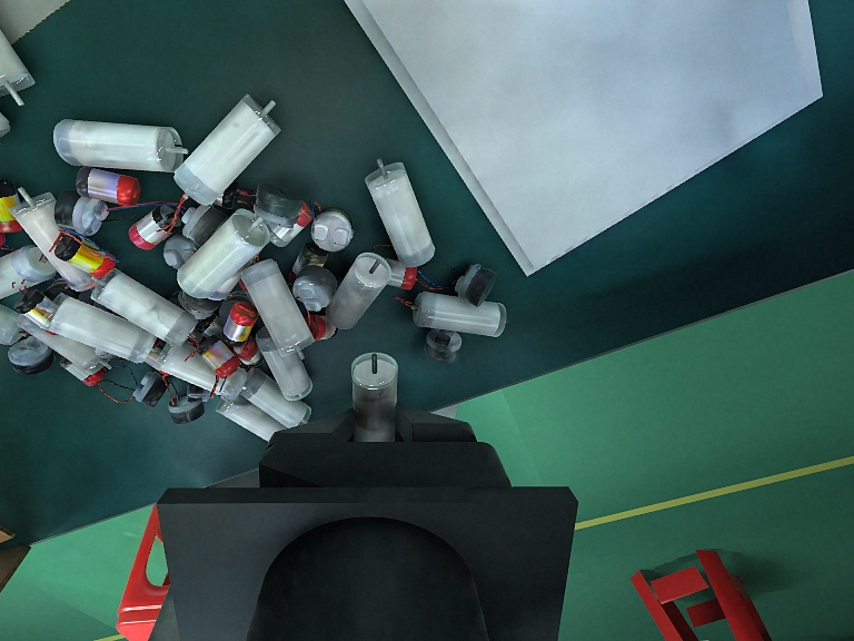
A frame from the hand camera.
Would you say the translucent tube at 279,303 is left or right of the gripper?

left

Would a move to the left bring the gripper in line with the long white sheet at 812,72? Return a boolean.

false

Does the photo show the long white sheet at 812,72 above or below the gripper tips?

above

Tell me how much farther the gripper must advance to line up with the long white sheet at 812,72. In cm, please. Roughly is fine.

~3 centimeters

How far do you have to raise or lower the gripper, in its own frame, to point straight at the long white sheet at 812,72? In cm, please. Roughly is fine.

up by 16 centimeters

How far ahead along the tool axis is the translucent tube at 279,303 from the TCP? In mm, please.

~31 millimeters

